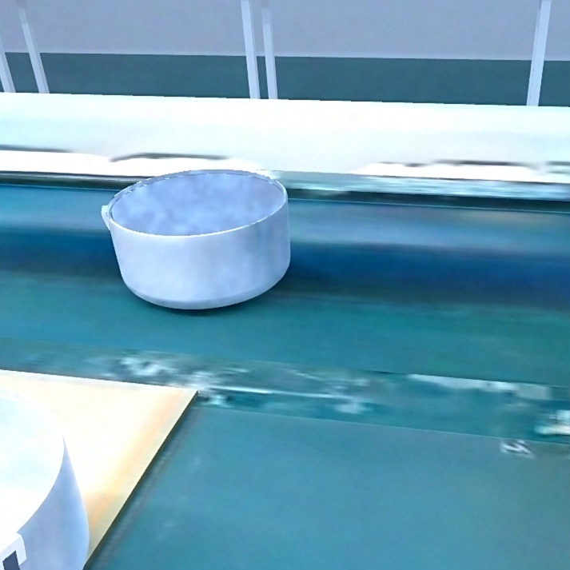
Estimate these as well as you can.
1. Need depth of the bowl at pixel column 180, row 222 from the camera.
77.8 centimeters.
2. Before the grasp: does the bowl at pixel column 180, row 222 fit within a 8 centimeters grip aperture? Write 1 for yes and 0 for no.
0
